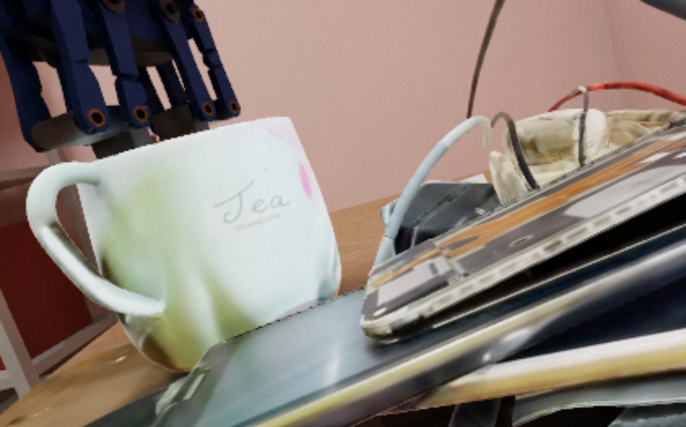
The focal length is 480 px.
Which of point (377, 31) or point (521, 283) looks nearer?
point (521, 283)

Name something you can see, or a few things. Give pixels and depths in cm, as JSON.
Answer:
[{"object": "dark grey phone", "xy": [262, 370], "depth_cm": 11.6}, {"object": "mug", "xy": [251, 192], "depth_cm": 17.8}, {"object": "open phone", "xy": [603, 181], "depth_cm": 12.7}]

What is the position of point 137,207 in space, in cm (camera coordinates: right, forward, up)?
(-6.8, 17.3, 0.2)

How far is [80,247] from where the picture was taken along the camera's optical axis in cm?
142.8

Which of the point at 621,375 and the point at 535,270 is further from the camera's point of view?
the point at 535,270

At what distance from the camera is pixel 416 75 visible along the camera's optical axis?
1.236 meters

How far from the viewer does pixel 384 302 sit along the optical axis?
0.354 ft

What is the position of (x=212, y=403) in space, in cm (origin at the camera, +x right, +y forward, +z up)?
(-2.7, 10.7, -4.0)

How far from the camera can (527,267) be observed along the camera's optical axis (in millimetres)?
93

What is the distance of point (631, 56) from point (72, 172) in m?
1.260

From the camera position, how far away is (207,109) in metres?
0.226

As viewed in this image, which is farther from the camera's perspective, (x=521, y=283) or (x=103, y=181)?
(x=103, y=181)

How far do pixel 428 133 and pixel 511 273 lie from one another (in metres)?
1.204

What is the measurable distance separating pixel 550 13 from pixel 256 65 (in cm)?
77.0

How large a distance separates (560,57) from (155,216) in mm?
1259

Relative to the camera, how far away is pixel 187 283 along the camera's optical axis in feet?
0.574

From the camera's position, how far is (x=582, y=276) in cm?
9.4

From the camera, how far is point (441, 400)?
9.2 centimetres
